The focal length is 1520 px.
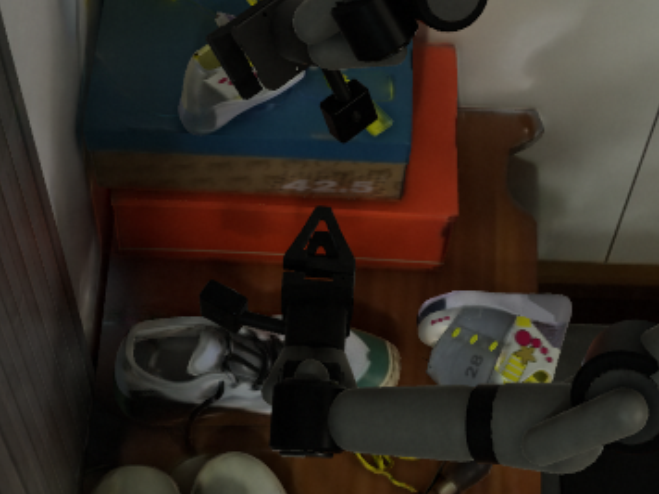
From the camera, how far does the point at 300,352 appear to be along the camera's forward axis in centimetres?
139.2

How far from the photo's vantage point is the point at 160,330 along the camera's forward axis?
1.60 meters

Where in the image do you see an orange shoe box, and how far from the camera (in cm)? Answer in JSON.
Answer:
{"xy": [273, 241], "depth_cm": 170.1}

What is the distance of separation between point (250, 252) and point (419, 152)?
225 mm

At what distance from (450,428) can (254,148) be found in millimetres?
438

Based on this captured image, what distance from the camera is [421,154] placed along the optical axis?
1.66 metres

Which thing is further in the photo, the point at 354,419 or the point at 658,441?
the point at 354,419

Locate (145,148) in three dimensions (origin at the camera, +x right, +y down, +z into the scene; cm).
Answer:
(-18.7, -10.0, 155.4)

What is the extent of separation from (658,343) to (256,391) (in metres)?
0.54

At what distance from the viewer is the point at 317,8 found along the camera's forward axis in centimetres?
122.3

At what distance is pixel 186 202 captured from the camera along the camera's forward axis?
1.63 m

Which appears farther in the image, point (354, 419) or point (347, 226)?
point (347, 226)

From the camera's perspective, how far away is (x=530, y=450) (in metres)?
1.18

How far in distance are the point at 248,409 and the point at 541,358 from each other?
314 millimetres

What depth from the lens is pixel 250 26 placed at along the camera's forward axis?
1.28 m

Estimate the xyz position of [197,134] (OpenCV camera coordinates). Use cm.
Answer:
(-13.2, -11.2, 151.8)

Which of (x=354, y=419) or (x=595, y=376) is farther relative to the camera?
(x=354, y=419)

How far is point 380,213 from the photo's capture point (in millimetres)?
1629
